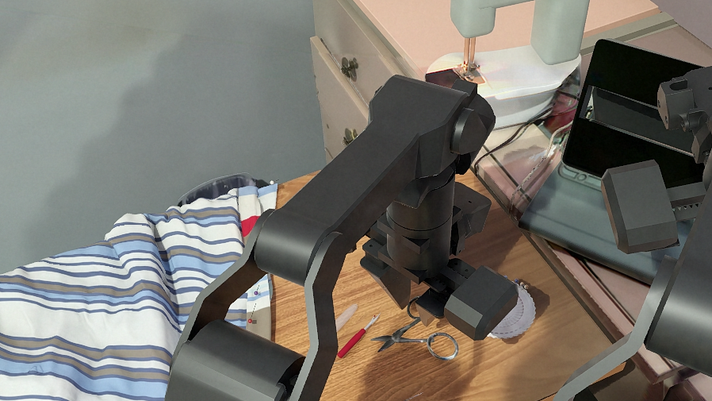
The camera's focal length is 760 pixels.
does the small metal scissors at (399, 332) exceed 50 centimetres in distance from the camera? Yep.
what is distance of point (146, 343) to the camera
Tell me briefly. Around 76.6 centimetres.
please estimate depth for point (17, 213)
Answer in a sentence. I'd estimate 156.9 centimetres.
